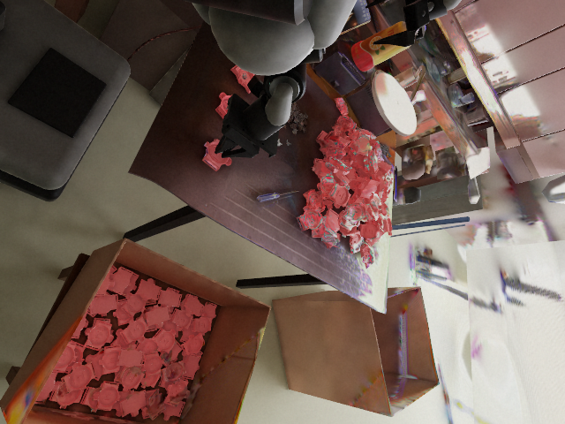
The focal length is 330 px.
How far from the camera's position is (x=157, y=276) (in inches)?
33.15

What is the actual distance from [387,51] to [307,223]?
500mm

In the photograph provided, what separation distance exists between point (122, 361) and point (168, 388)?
142mm

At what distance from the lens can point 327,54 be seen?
34.14 inches

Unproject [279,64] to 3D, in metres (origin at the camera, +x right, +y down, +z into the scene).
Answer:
(-0.002, -0.092, 0.203)

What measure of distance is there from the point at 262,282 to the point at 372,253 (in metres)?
0.489

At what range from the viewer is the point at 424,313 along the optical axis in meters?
1.364

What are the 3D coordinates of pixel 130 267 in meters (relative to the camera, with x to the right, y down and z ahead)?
(-0.383, 0.139, 0.821)

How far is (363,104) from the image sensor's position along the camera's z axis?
3.198ft

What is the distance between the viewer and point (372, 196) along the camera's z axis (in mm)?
819

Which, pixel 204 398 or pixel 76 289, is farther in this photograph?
pixel 204 398

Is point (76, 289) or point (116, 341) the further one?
point (116, 341)

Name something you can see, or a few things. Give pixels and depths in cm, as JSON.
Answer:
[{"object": "brown cardboard box", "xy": [348, 332], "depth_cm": 117.9}]

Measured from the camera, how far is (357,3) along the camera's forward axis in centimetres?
77.1

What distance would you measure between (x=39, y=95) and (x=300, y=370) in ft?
4.245

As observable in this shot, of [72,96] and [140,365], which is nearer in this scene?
[140,365]

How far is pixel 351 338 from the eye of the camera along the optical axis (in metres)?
1.171

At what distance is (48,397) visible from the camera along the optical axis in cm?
66.1
